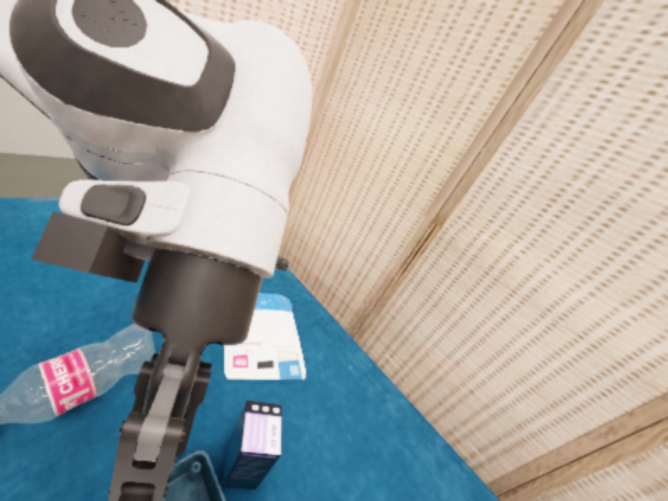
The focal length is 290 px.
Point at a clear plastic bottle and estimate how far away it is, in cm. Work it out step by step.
Location: (63, 388)
Edge pixels: (59, 356), (83, 403)
Apparent size = √((83 − 59)² + (403 − 356)²) = 53 px
True size ≈ 5.8 cm
Distance = focal length × true size ÷ apparent size = 290 × 5.8 ÷ 53 = 31.7 cm
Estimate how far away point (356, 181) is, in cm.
77.4
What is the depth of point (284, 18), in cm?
64.3
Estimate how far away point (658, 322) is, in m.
0.426
